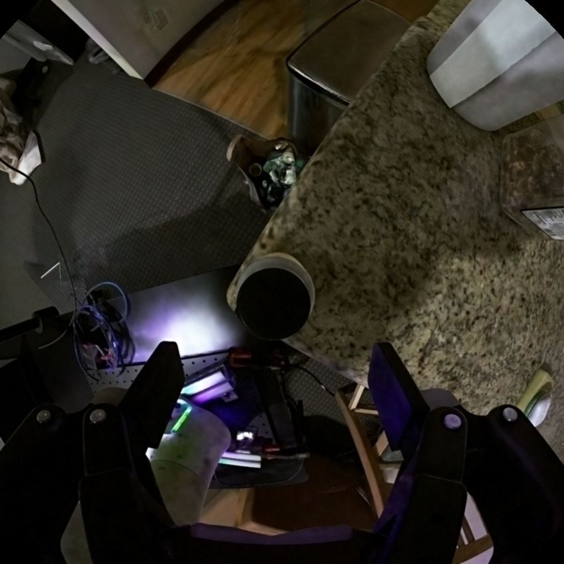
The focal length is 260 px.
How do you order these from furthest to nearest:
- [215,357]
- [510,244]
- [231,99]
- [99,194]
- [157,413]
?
1. [99,194]
2. [231,99]
3. [215,357]
4. [510,244]
5. [157,413]

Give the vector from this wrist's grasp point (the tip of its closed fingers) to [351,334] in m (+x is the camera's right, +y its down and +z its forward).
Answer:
(0.071, 0.024, 0.143)

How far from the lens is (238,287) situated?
154 millimetres

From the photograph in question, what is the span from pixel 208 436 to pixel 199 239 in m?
0.972

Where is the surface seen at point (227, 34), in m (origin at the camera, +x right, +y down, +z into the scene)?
(-0.326, -1.489, 1.005)

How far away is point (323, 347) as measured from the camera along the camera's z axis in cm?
24.8

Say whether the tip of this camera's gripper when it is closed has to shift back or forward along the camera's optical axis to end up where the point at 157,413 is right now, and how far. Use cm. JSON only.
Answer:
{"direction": "back", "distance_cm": 3.4}

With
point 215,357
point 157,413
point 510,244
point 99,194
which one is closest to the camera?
point 157,413

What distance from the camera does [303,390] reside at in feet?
4.271

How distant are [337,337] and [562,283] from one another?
0.400m

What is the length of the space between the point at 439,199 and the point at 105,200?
1.541m

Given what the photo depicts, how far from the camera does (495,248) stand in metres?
0.230

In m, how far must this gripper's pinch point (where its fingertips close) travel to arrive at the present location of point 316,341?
0.152

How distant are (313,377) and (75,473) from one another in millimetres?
1332

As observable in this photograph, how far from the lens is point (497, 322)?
9.58 inches

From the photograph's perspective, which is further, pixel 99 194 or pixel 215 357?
pixel 99 194

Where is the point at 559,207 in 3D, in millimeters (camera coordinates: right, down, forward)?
(265, -71, 132)

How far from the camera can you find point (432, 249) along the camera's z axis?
23.2cm

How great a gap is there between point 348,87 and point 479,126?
1.339 ft

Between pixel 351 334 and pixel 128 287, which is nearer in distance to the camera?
pixel 351 334

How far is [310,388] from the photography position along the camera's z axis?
129.9cm

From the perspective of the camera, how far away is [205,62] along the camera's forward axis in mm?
1040

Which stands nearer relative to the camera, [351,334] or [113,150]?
[351,334]

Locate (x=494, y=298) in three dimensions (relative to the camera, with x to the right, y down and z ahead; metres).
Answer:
(0.262, 0.021, 0.239)

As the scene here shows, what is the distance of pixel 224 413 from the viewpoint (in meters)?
0.500

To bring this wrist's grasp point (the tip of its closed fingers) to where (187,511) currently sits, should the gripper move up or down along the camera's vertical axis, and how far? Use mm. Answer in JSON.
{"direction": "down", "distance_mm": 288}

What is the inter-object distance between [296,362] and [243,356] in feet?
2.833
